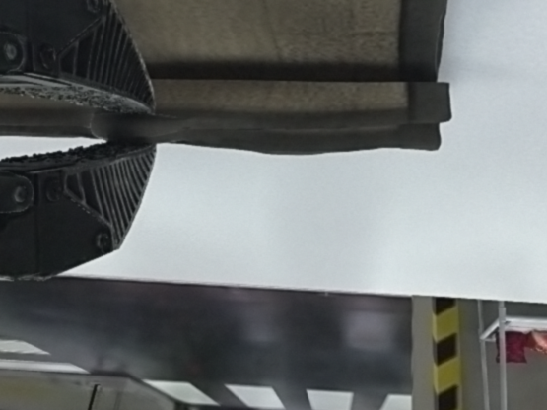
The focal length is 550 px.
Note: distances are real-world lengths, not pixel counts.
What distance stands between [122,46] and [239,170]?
19.2 centimetres

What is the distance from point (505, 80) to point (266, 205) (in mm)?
197

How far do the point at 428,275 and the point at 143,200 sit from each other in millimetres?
249

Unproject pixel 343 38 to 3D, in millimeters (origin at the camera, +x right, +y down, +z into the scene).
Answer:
(30, -71, 233)

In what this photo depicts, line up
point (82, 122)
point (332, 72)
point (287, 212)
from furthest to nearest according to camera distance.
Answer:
point (287, 212) > point (332, 72) > point (82, 122)

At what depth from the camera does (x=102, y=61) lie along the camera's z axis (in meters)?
0.157

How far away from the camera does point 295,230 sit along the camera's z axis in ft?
1.411

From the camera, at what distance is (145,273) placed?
1.845 ft

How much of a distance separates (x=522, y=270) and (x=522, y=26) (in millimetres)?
289

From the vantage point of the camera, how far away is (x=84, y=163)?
151 millimetres

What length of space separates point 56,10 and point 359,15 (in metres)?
0.121

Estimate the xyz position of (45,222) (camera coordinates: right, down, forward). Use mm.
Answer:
(-51, 4, 136)

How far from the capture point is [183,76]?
0.898 feet

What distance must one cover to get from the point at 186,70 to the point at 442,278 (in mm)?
319

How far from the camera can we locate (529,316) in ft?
5.444

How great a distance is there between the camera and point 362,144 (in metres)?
0.202

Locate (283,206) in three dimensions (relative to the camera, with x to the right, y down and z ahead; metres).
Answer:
(0.008, 0.001, 0.396)

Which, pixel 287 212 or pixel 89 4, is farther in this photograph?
pixel 287 212

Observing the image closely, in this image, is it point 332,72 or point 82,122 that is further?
point 332,72

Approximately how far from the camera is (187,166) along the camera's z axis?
1.186 ft

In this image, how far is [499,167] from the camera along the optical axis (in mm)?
313

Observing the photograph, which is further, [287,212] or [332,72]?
[287,212]

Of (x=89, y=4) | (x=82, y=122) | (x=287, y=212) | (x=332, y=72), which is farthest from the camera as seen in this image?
(x=287, y=212)
